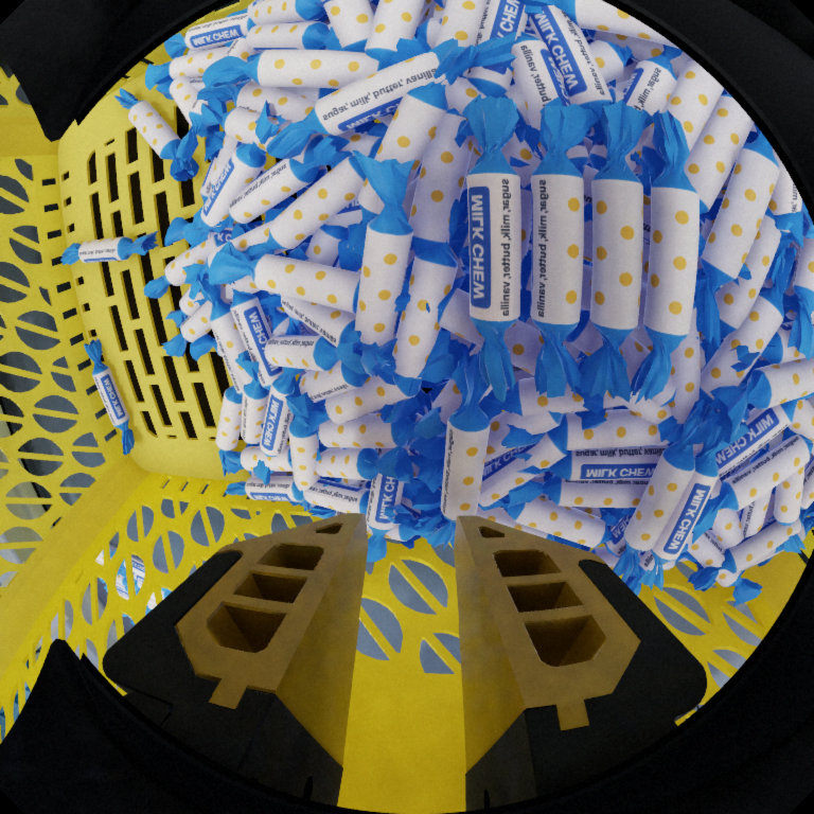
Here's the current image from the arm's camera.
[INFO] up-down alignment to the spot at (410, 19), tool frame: Up by 0.133 m.
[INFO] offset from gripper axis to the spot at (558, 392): Right by 0.036 m; up by 0.034 m.
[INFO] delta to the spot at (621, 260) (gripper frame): Right by 0.046 m; up by 0.068 m; forward by 0.009 m.
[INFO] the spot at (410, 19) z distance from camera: 0.065 m.
